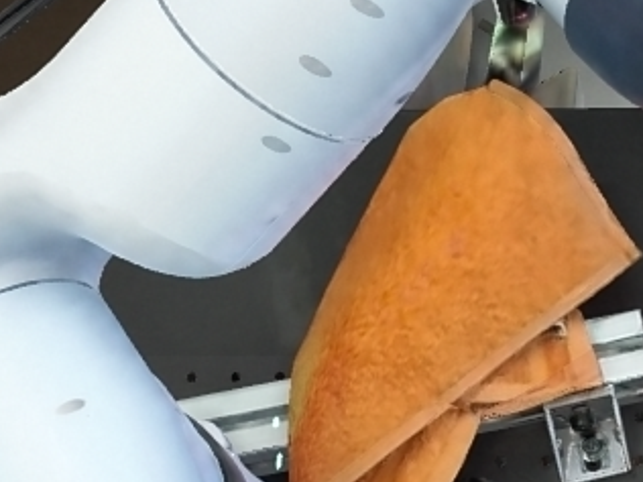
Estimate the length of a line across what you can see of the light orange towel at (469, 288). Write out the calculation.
Real size: about 22.3 cm
Opposite edges: (289, 455), (591, 177)
Apparent size = sqrt((591 - 289)^2 + (455 - 177)^2) = 410 px
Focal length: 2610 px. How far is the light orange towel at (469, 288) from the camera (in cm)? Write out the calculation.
Distance = focal length * real size / apparent size = 2610 * 22.3 / 410 = 142.0 cm
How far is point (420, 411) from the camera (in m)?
1.373
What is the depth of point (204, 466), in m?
1.202
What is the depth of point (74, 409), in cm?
100.1
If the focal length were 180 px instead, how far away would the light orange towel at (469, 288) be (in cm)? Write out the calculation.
Distance = focal length * real size / apparent size = 180 * 22.3 / 410 = 9.8 cm
